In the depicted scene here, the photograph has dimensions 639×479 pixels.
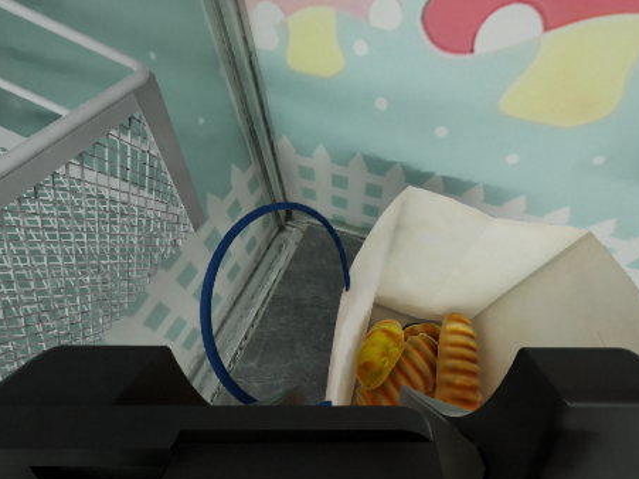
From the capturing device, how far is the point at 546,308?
0.25m

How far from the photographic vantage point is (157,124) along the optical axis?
10.8 cm

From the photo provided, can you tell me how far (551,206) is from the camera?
0.36m

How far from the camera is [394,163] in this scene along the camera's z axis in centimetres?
41.7

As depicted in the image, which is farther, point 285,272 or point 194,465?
point 285,272

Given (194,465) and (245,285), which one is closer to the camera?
(194,465)

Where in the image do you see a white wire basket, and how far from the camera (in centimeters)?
[16,173], 7.7 centimeters

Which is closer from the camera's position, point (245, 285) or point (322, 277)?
point (322, 277)

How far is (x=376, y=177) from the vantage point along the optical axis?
0.45 meters

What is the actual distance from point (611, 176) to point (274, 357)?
494 mm

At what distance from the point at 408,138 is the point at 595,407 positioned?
387mm

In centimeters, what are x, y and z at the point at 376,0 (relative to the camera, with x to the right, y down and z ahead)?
(5.8, -23.0, 27.8)

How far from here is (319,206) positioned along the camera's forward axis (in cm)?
56.5

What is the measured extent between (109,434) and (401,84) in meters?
0.37

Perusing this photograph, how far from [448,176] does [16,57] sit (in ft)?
1.36

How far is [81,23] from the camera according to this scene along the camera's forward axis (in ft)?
0.77

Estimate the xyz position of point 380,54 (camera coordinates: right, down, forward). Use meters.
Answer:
(0.070, -0.201, 0.313)

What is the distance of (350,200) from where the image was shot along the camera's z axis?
1.700 ft
